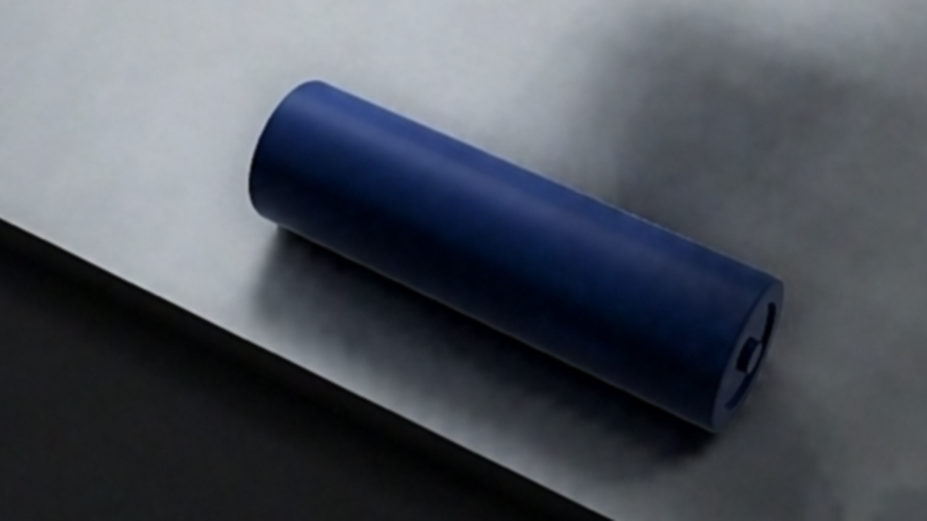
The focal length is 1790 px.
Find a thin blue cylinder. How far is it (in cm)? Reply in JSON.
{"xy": [353, 202], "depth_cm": 16.7}
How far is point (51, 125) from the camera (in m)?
0.194
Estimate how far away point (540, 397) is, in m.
0.165
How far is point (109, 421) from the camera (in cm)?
17.5
